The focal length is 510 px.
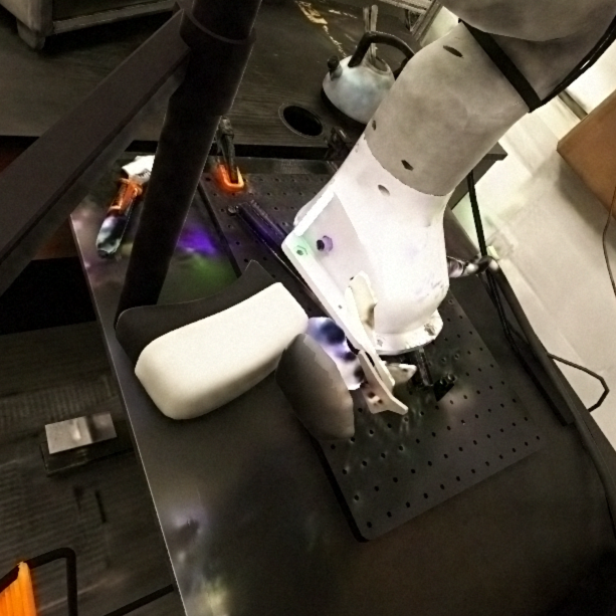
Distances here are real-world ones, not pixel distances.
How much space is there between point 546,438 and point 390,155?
0.419m

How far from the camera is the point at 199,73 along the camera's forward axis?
0.268 m

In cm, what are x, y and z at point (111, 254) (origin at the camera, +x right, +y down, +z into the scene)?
(-20.2, -5.5, 51.9)

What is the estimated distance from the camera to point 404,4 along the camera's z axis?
1.308 m

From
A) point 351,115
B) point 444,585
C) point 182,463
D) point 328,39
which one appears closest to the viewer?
point 182,463

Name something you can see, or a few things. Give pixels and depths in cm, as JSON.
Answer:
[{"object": "orange handled clamp", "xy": [221, 136], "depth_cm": 64.4}, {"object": "white black padded headgear", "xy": [259, 334], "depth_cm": 43.2}]

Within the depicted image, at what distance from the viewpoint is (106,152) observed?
201mm

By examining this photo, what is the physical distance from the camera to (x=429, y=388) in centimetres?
58.8

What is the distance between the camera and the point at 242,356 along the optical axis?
413 millimetres

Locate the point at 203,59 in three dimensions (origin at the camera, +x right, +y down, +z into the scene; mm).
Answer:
(-54, -128, 262)

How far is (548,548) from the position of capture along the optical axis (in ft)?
1.799

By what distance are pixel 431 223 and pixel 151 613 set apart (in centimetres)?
95.5

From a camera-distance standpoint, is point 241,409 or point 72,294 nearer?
point 241,409

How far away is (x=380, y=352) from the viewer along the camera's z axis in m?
0.536

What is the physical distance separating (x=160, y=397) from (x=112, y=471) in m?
0.829

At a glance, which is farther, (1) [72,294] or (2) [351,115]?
(1) [72,294]

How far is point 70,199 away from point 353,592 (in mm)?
396

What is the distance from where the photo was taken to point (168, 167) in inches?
12.62
